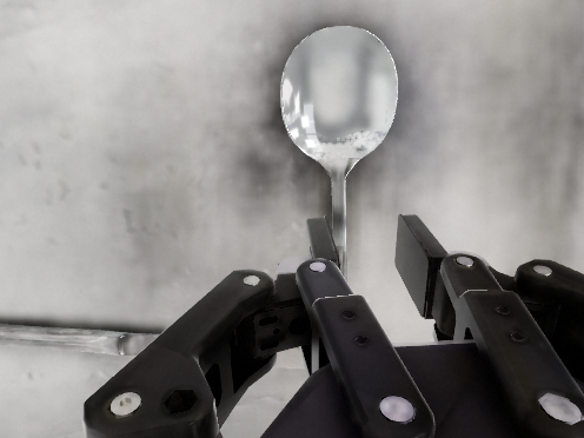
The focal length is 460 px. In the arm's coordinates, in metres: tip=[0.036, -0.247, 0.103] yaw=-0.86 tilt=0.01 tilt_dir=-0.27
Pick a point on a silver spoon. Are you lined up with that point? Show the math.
Silver spoon: at (343, 112)
Where the gripper would land: (351, 215)
Error right in the image ~ -0.005 m
Error up in the image ~ 0.044 m
Image right, in the arm's axes = (cos(yaw), sin(yaw)) = (cos(-0.86), sin(-0.86)) = (0.652, -0.758)
Image up, in the arm's axes = (-sin(yaw), cos(yaw)) = (0.758, 0.652)
Move = error right * image right + error up * image up = -0.005 * (0.652, -0.758) + 0.044 * (0.758, 0.652) = (0.030, 0.032) m
Goal = tip + move = (0.036, -0.247) + (0.030, 0.032) = (0.066, -0.215) m
Length of the move = sqrt(0.030**2 + 0.032**2) = 0.044 m
Lined up (within 0.02 m)? 0.044 >= 0.02, so no
